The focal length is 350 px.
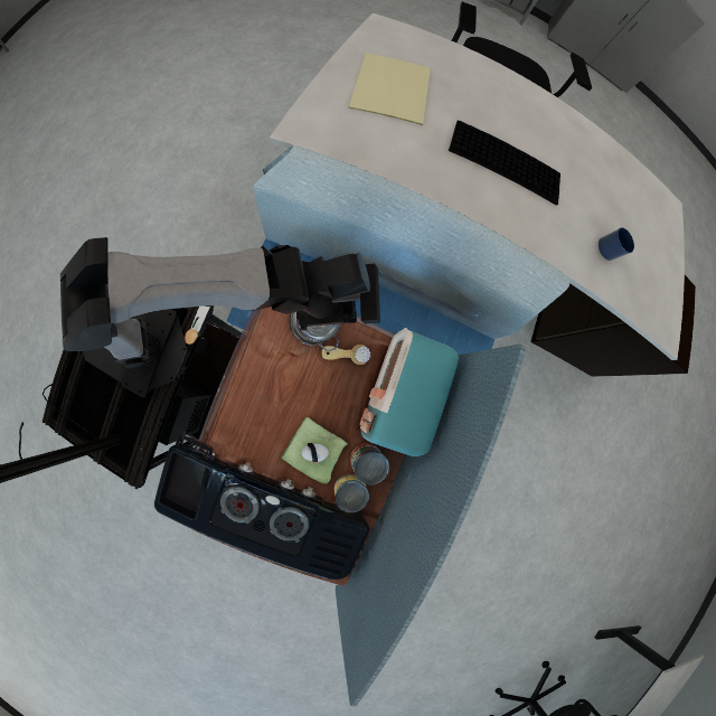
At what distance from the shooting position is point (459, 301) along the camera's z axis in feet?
2.81

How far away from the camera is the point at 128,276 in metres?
0.29

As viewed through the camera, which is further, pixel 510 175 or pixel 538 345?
pixel 538 345

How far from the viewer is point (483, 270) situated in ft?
2.32

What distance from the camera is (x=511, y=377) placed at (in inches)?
17.84

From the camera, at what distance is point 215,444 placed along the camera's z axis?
0.69 metres

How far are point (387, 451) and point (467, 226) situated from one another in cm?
50.6

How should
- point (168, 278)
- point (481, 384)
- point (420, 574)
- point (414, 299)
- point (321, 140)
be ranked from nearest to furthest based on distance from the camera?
point (168, 278)
point (420, 574)
point (481, 384)
point (321, 140)
point (414, 299)

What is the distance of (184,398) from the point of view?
37.55 inches

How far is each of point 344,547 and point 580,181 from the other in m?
1.24

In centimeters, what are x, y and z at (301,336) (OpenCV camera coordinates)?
(-11.9, -4.6, 73.0)

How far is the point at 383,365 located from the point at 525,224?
0.56m

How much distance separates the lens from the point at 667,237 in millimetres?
926

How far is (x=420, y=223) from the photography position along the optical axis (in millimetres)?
679

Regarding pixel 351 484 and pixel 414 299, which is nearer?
pixel 351 484

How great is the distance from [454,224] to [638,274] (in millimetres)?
762

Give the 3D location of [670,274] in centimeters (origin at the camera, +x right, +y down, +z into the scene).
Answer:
(116.3, -31.0, 91.3)
